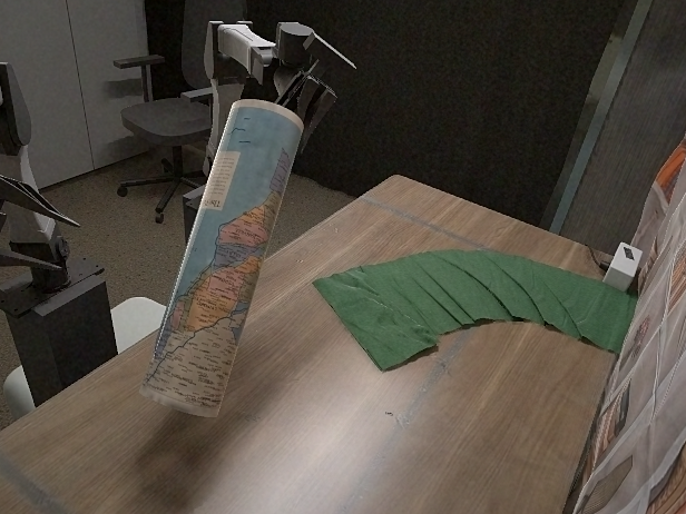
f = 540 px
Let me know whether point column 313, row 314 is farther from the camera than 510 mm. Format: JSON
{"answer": true}
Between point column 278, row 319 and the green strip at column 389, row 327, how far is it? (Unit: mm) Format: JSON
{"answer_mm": 219}
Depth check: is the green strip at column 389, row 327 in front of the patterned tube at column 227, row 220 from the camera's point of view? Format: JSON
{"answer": false}
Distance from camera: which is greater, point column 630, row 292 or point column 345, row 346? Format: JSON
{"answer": "point column 630, row 292"}
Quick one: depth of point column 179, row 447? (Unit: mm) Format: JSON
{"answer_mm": 809}
